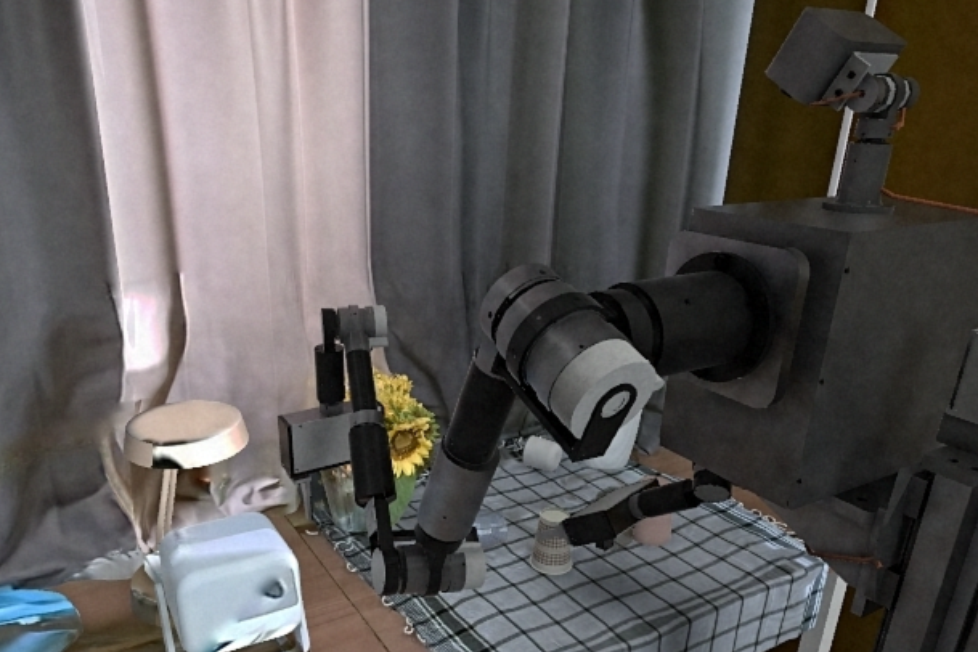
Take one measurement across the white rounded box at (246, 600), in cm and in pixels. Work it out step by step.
Physical size: about 18.2 cm
Edges: (160, 616), (300, 591)
Apparent size = sqrt((300 - 160)^2 + (616 - 591)^2) = 142 px
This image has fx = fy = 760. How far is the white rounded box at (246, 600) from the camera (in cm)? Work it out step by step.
Depth = focal length * physical size / apparent size = 760 * 18.2 / 142 = 97.4 cm
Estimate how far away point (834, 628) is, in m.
1.525
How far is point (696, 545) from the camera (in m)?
1.370
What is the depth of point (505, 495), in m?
1.537
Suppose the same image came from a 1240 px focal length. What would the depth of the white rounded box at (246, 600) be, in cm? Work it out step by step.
Depth = focal length * physical size / apparent size = 1240 * 18.2 / 142 = 158.9 cm
